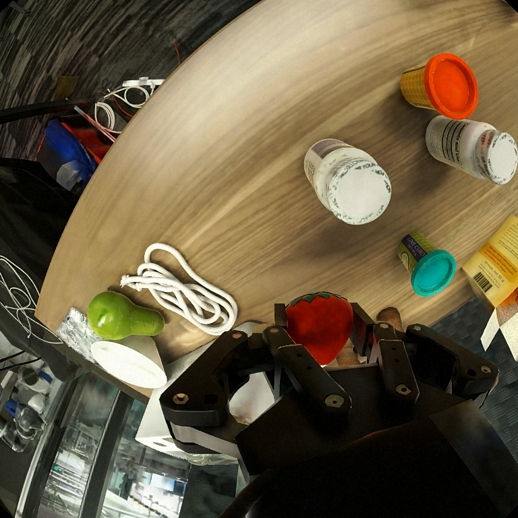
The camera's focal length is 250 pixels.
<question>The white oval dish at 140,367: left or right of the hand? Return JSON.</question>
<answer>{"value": "left"}</answer>
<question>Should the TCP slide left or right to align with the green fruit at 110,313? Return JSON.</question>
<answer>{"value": "left"}</answer>
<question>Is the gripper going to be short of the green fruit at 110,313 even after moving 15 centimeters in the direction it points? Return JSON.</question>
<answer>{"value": false}</answer>
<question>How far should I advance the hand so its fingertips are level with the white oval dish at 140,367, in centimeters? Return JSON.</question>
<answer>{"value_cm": 14.1}</answer>
